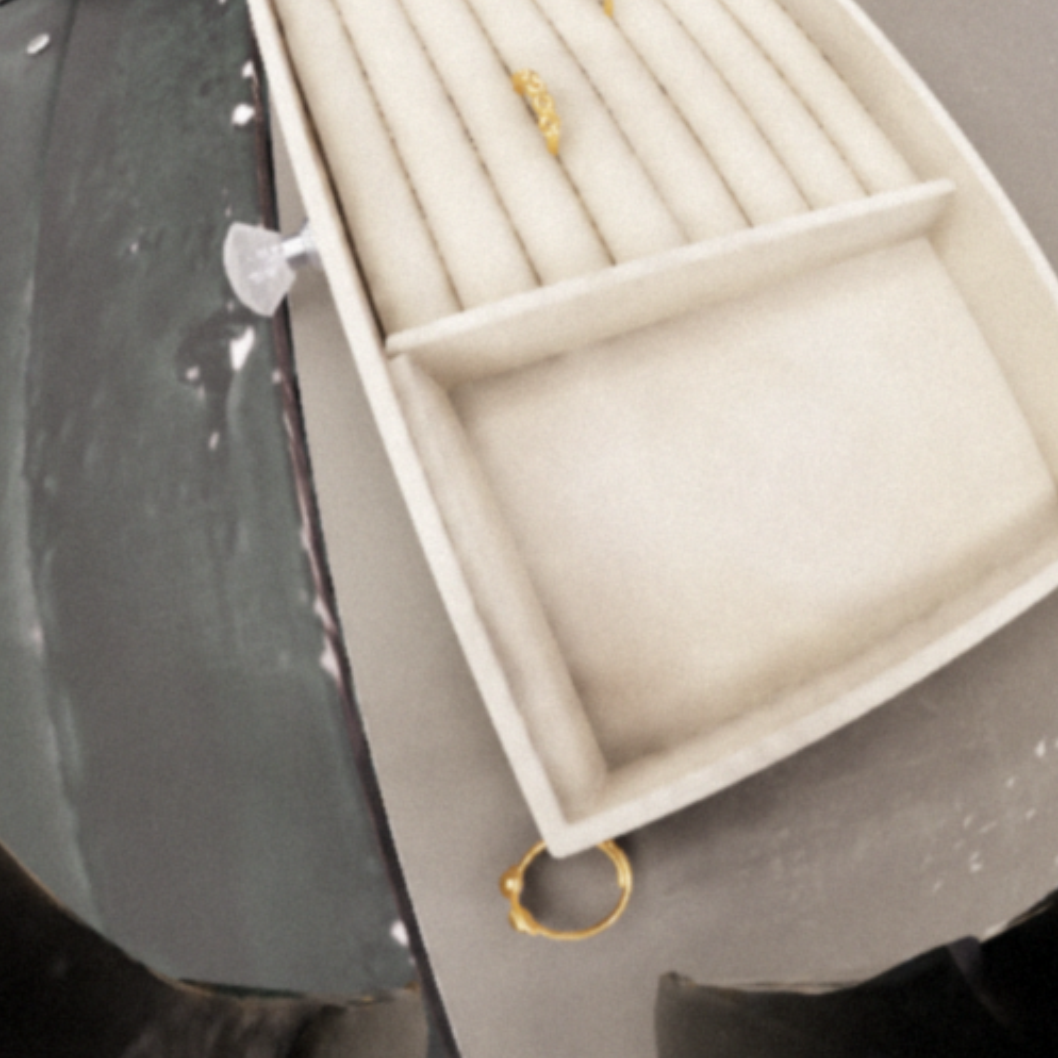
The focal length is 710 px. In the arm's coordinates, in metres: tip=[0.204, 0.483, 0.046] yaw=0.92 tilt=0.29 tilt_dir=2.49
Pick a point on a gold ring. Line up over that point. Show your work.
Gold ring: at (529, 924)
Spot straight below the gripper: (534, 880)
Offset right in the image ≈ -0.002 m
Offset up in the image ≈ -0.006 m
Image right, in the arm's axes = (cos(yaw), sin(yaw)) = (cos(0.92), sin(0.92)) = (0.606, 0.796)
Image up, in the arm's axes = (-sin(yaw), cos(yaw)) = (-0.796, 0.606)
Move = offset right × image right + offset up × image up = -0.002 × (0.606, 0.796) + (-0.006) × (-0.796, 0.606) = (0.004, -0.005) m
Goal = tip + move = (0.204, 0.483) + (0.004, -0.005) = (0.208, 0.478) m
Length of the move = √(0.004² + (-0.005)²) = 0.006 m
Lined up already (within 0.02 m)? 0.006 < 0.02, so yes
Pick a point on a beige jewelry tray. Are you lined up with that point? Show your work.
Beige jewelry tray: at (586, 348)
Spot straight below the gripper: (534, 880)
Offset right in the image ≈ 0.010 m
Offset up in the image ≈ 0.099 m
Image right, in the arm's axes = (cos(yaw), sin(yaw)) = (cos(0.92), sin(0.92)) = (0.606, 0.796)
Image up, in the arm's axes = (-sin(yaw), cos(yaw)) = (-0.796, 0.606)
Move = offset right × image right + offset up × image up = 0.010 × (0.606, 0.796) + 0.099 × (-0.796, 0.606) = (-0.073, 0.068) m
Goal = tip + move = (0.204, 0.483) + (-0.073, 0.068) = (0.131, 0.551) m
Length of the move = √((-0.073)² + 0.068²) = 0.100 m
Lined up (within 0.02 m)? 0.100 ≥ 0.02, so no
